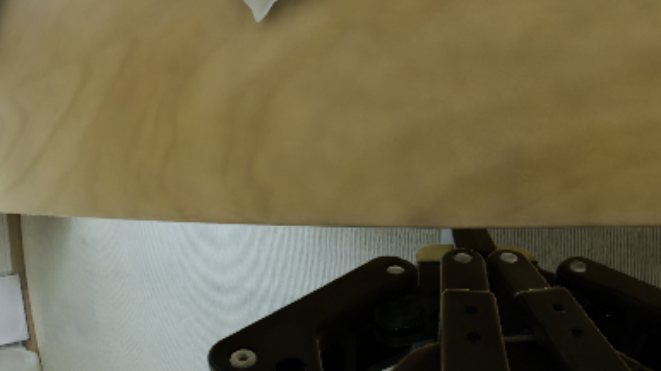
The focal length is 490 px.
The left/right displacement of pixel (60, 159) relative to the tool tip is 17cm left.
Looking down the gripper's axis, the fingertips are behind pixel (60, 159) by 2cm.
Looking through the wrist camera, the vertical separation between the gripper's forward line and pixel (60, 159) is 2cm up.
